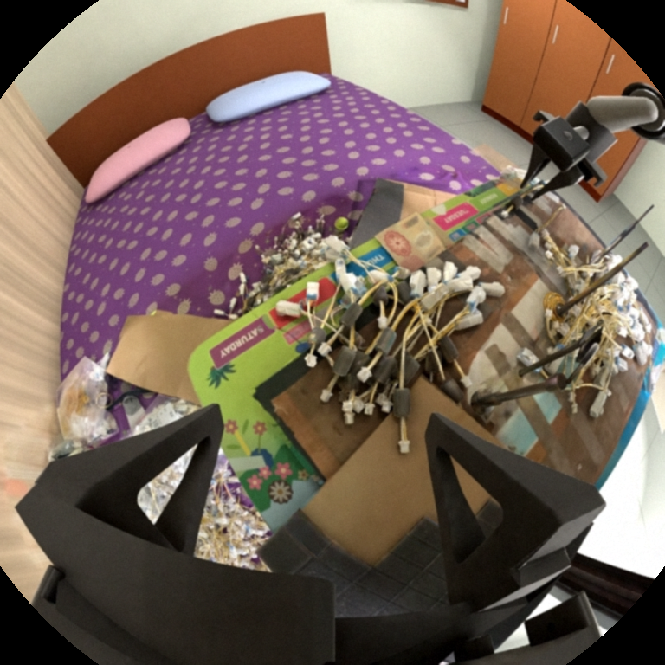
Input: how far between the wire at (403, 407) and the spot at (200, 411)
Give it in inches.
Output: ~5.2 inches.
Input: Which is farther out, the spot at (177, 376) or the wire at (403, 407)?
Output: The spot at (177, 376).
Input: Looking at this photo, what's the depth of the spot at (421, 345)? Give it in inches.
Output: ~8.7 inches.
Input: How far away does the spot at (341, 469) sit from the point where this was shot? Give it in inches.
Output: ~7.3 inches.
Input: Give me the range from the camera to the spot at (371, 610). Give it in inches.
Output: ~5.4 inches.
Input: Compare the depth of the spot at (429, 606) and the spot at (16, 314). Which is farther?
Output: The spot at (16, 314).
